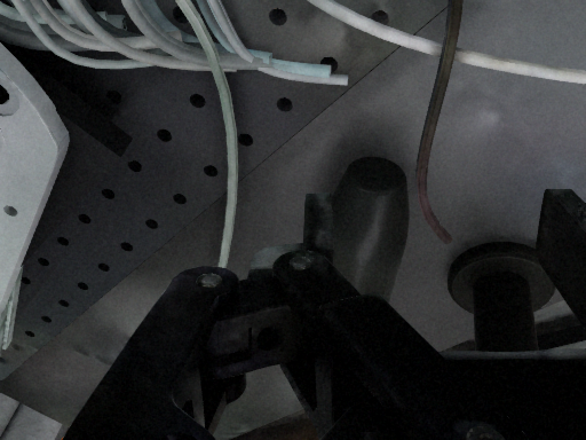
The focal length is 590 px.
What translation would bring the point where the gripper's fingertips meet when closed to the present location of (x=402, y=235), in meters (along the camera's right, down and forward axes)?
(0.007, 0.007, 0.081)

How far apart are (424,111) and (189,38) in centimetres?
9.9

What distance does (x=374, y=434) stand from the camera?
86 mm

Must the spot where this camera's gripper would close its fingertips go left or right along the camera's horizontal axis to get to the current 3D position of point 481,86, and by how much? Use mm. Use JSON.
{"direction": "right", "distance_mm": 35}

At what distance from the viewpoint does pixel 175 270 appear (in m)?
0.34

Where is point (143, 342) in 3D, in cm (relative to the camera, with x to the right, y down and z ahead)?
(-2.5, 2.1, 10.0)

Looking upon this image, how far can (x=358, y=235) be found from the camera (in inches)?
9.70

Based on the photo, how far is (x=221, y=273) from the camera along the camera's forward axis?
0.395ft

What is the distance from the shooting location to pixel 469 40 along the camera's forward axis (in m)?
0.22

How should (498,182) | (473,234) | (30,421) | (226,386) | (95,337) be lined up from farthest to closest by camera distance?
(30,421), (95,337), (473,234), (498,182), (226,386)

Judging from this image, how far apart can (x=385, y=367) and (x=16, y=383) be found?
45.7 centimetres

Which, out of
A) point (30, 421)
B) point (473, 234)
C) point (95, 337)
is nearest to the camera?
point (473, 234)

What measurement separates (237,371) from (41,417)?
0.86 m

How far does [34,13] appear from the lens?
0.22 metres

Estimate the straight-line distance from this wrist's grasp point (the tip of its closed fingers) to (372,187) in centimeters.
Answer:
6.7

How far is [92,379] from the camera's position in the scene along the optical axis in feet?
1.45

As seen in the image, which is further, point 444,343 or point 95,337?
point 95,337

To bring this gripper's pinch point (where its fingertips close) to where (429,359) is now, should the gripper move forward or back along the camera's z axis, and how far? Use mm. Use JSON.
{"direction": "back", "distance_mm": 84}

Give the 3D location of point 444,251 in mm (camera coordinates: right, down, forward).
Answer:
(76, 16, 296)

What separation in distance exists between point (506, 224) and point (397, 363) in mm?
209

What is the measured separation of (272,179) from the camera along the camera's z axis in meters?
0.28

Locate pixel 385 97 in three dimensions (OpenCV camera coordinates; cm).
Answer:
(3.8, -5.0, 24.3)

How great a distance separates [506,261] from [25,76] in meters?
0.22

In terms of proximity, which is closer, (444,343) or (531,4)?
(531,4)

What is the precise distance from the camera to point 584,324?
0.14m

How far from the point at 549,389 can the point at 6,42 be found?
0.693 feet

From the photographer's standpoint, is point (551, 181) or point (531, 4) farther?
point (551, 181)
